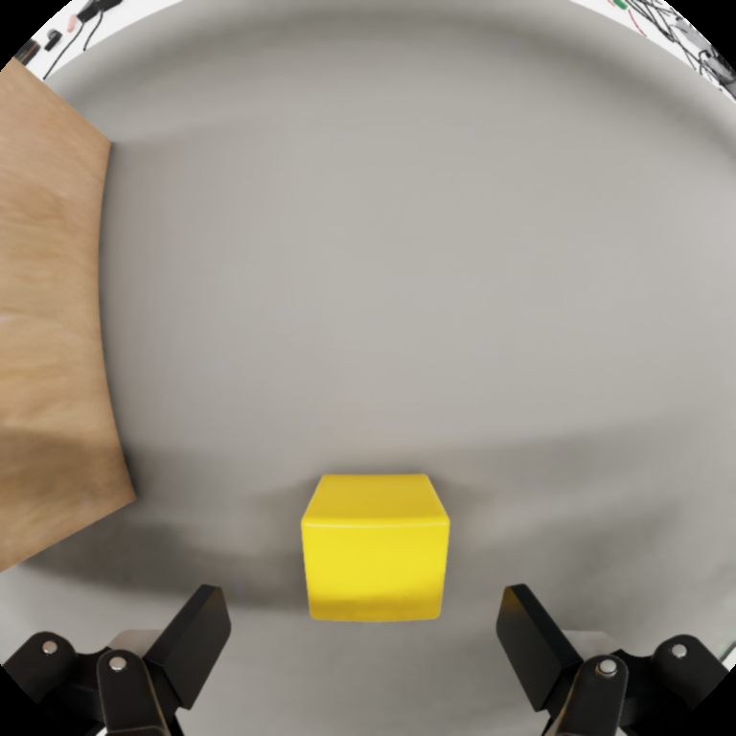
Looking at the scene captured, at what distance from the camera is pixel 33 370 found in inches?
3.72

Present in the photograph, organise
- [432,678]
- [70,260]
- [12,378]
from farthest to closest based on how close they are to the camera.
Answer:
[432,678]
[70,260]
[12,378]

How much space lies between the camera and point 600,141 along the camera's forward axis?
0.147 metres

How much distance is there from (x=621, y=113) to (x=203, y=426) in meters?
0.373

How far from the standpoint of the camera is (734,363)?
0.145 m

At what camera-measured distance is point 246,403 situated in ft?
0.491

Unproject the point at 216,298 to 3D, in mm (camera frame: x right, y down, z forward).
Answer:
(-77, -35, 150)

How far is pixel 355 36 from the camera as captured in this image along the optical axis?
0.150 metres

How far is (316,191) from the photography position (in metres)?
0.150

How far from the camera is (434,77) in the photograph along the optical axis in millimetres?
149

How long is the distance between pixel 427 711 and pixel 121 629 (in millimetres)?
256

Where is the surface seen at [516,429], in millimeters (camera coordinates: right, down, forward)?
(73, 31, 148)

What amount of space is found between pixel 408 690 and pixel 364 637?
7.2 cm

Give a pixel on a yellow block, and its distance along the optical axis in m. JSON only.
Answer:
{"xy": [378, 540], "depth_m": 0.097}

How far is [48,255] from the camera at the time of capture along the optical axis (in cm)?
10.6

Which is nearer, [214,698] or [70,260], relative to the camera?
[70,260]

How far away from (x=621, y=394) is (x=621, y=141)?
18.9 centimetres
